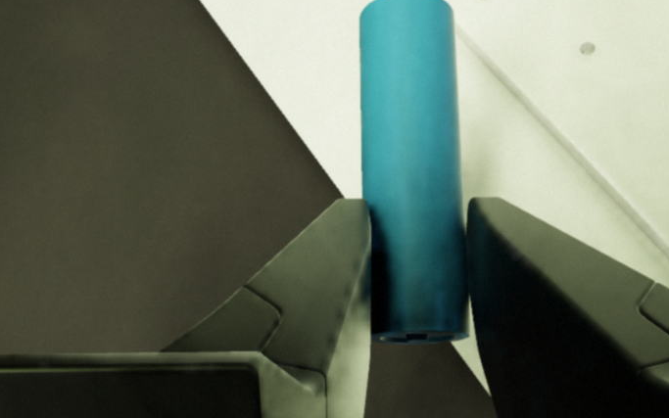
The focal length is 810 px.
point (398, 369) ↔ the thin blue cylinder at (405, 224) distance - 0.091 m
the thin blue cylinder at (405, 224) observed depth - 0.107 m
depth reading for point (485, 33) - 0.197 m
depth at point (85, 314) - 0.223 m
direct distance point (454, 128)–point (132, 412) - 0.083 m
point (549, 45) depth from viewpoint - 0.190 m
